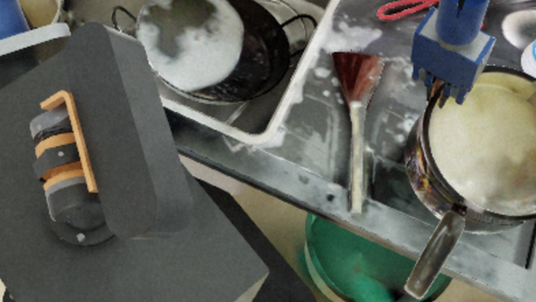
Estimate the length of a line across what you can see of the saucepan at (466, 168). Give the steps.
Actual span: about 20.4 cm
Edge pixels: (427, 108), (507, 230)
Span in pixels = sqrt((507 - 427)^2 + (230 - 108)^2) = 146 px
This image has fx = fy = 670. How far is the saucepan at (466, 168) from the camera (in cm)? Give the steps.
Depth = focal length * actual span / span in pixels = 670 * 20.4 / 146 = 93.6 cm
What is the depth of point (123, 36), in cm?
47.9
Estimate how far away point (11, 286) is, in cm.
56.0
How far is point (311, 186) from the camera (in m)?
1.01
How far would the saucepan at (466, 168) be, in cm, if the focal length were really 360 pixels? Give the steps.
Depth = focal length * actual span / span in pixels = 360 * 20.4 / 146 = 50.3 cm
